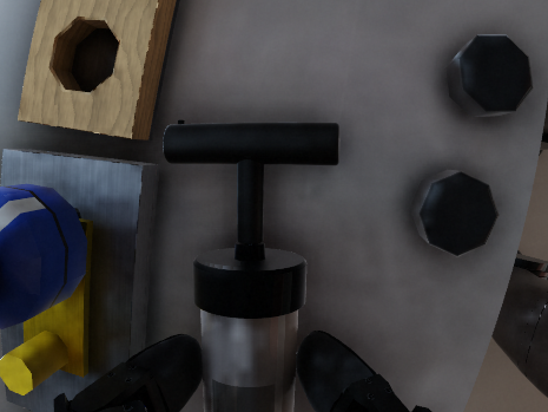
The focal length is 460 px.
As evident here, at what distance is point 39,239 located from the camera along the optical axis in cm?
12.8

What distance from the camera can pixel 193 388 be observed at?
15.0cm

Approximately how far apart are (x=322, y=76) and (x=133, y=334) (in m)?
0.129

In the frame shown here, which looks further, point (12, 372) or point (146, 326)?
point (146, 326)

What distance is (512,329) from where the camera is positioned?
36.9cm

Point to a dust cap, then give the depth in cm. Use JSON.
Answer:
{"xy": [487, 77], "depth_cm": 14.4}

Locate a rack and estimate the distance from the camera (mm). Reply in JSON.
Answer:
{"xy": [81, 12], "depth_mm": 161}

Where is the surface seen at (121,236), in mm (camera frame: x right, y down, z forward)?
(-59, 12, 171)

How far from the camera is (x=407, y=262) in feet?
0.580

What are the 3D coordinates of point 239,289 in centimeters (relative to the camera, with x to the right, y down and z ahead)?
(-1.0, 2.5, 13.8)

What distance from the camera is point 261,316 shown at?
139mm

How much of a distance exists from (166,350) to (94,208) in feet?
0.209

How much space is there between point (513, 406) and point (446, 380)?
0.959 m

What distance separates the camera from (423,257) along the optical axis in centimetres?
17.6

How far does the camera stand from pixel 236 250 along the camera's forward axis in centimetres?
15.4

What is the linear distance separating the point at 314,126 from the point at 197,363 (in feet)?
0.296

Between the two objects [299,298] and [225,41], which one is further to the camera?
[225,41]

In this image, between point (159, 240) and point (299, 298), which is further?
point (159, 240)

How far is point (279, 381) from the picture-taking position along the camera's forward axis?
0.485 feet
